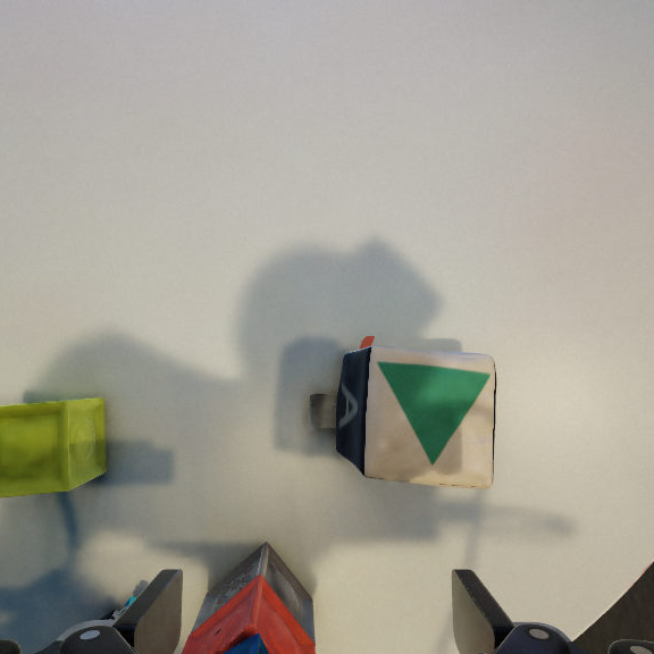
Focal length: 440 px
**Is the separation between the red block seen at column 278, row 636 and the tool tip below 25 centimetres? (yes/no)**
Yes

**Find: distance between gripper tips and the yellow-green block seen at column 40, row 429.**
20.8 centimetres

**Q: fingertip offset to the spot at pixel column 620, row 466 in gripper frame?**
23.1 centimetres right, then 0.7 centimetres up, then 18.7 centimetres forward

**remaining fingertip advance to the spot at pixel column 292, row 159?**
16.6 centimetres

**Gripper needs to go left or right to reach the spot at pixel column 292, row 159?**
Left

**From the jaws, how far left or right is the spot at pixel column 28, row 547?**
20.3 centimetres left

**I want to know how far the spot at pixel column 28, row 547 is from the camera.**
31.0 centimetres

